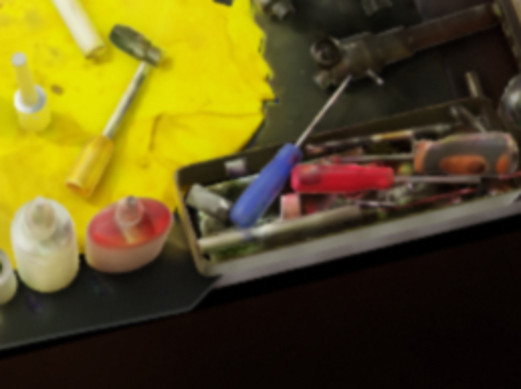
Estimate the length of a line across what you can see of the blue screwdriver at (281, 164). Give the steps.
True span ~ 13.4 cm
Edges: (236, 225), (349, 74)
Span in pixels = sqrt((349 - 236)**2 + (225 - 74)**2) = 189 px
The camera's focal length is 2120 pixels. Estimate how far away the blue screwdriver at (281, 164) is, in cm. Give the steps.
Depth = focal length * true span / span in pixels = 2120 * 13.4 / 189 = 150.3 cm
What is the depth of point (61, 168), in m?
1.492
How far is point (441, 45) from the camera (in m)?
1.522
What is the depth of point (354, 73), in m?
1.493
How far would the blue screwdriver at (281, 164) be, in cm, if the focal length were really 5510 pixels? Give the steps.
Depth = focal length * true span / span in pixels = 5510 * 13.4 / 189 = 390.7 cm
